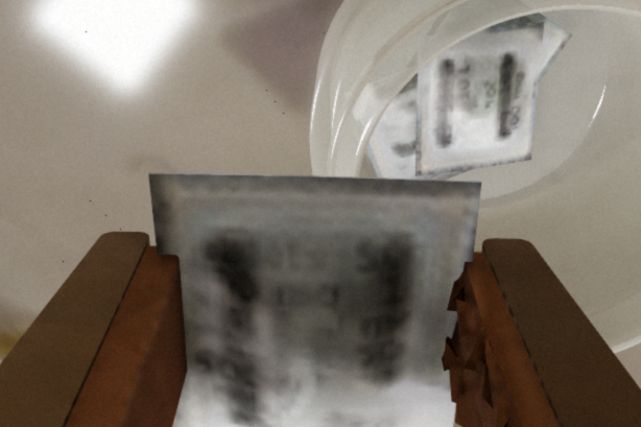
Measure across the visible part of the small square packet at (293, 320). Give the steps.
Real span ≈ 2.4 cm
Edge pixels: (183, 316), (455, 326)
Span in pixels = sqrt((455 - 183)^2 + (326 - 316)^2) = 272 px
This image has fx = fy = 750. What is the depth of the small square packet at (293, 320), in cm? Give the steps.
Depth = focal length * real span / span in pixels = 750 * 2.4 / 272 = 6.6 cm
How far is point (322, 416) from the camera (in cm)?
6.8
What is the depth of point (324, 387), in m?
0.067
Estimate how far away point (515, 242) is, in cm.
6.5
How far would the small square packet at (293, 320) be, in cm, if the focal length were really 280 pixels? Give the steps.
Depth = focal length * real span / span in pixels = 280 * 2.4 / 272 = 2.5 cm
